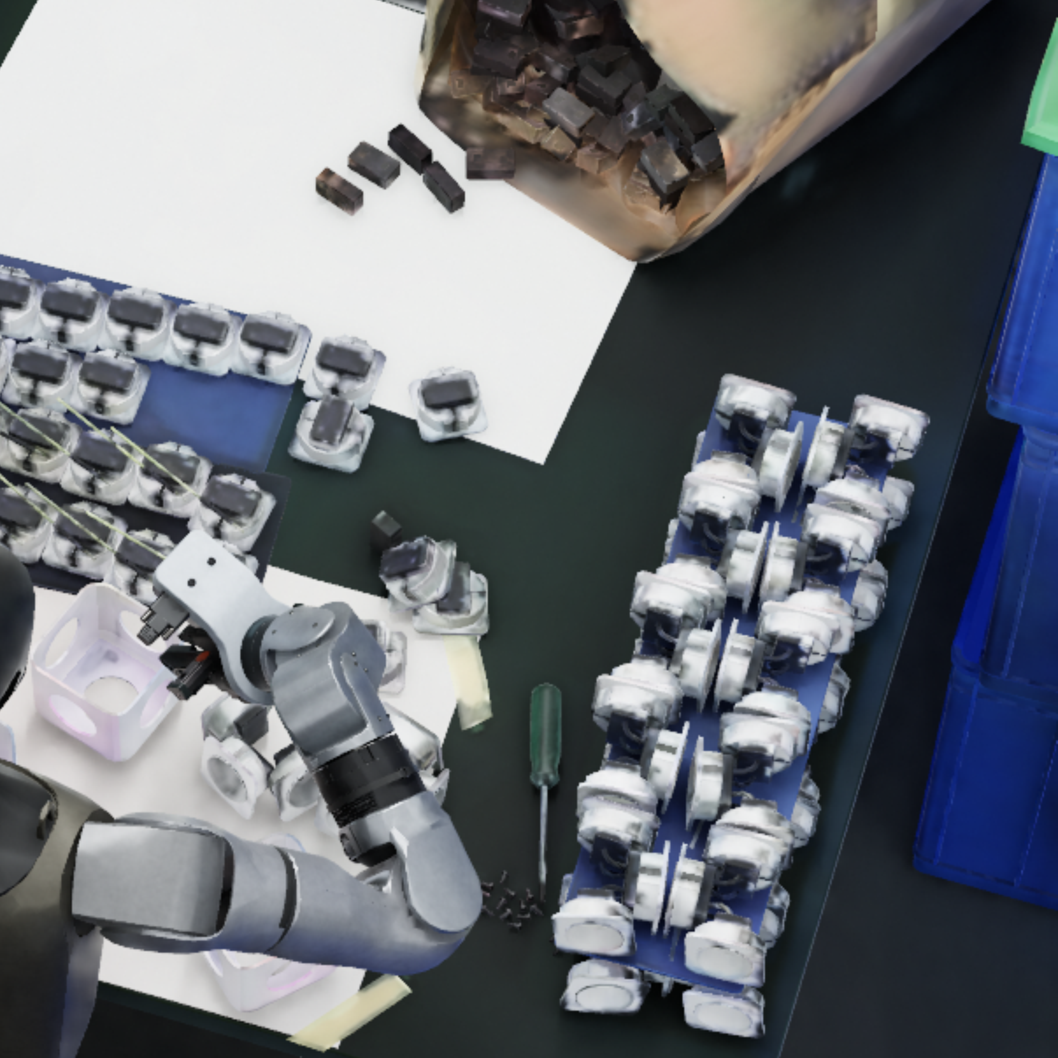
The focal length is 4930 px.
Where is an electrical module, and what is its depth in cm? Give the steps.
Position in the image: (195, 330)
Edge pixels: (193, 371), (212, 303)
Size in the image = √((212 − 193)² + (371 − 303)²) = 71 px
Physical size ≈ 5.0 cm
Depth = focal length × physical size ÷ size in the image = 4930 × 5.0 ÷ 71 = 347.2 cm
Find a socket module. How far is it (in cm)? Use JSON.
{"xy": [830, 536], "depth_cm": 327.1}
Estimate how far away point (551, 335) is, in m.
3.461
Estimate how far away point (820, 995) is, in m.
4.049
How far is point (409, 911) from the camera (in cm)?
300.5
